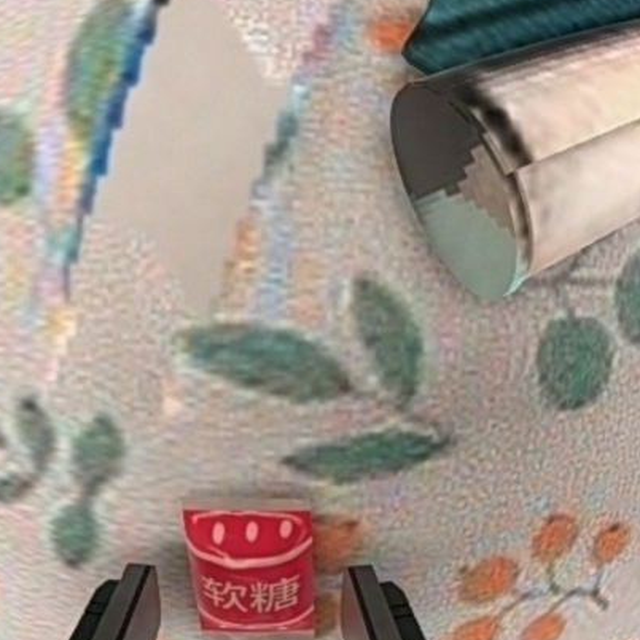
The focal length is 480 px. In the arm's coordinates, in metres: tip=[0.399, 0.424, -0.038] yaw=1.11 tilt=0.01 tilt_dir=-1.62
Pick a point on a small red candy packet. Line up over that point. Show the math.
Small red candy packet: pixel (269, 586)
Spot straight below the gripper: (250, 586)
Error right in the picture ≈ 0.004 m
Error up in the picture ≈ 0.000 m
Picture right, in the arm's axes = (cos(yaw), sin(yaw)) = (cos(1.11), sin(1.11)) = (0.445, 0.896)
Picture up, in the arm's axes = (-sin(yaw), cos(yaw)) = (-0.896, 0.445)
Move = error right × picture right + error up × picture up = 0.004 × (0.445, 0.896) + 0.000 × (-0.896, 0.445) = (0.002, 0.004) m
Target = tip + move = (0.399, 0.424) + (0.002, 0.004) = (0.401, 0.428) m
Distance to move = √(0.002² + 0.004²) = 0.004 m
Lined up to begin with (within 0.02 m)? 0.004 < 0.02, so yes
